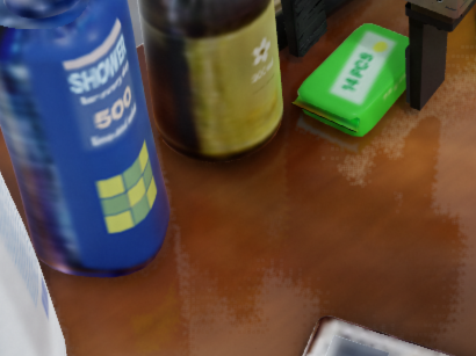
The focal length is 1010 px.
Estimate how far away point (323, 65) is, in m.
0.617
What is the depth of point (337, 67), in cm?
61.4
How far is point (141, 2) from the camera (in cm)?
53.8
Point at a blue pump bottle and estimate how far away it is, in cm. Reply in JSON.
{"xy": [105, 157], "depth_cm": 47.8}
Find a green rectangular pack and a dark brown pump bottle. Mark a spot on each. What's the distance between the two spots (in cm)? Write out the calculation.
Green rectangular pack: pixel (338, 86), depth ≈ 60.2 cm
Dark brown pump bottle: pixel (207, 94), depth ≈ 54.9 cm
Offset across the image ≈ 8.0 cm
Depth offset = 60.2 − 54.9 = 5.3 cm
Total distance = √(offset across the image² + depth offset²) = √(8.0² + 5.3²) = 9.6 cm
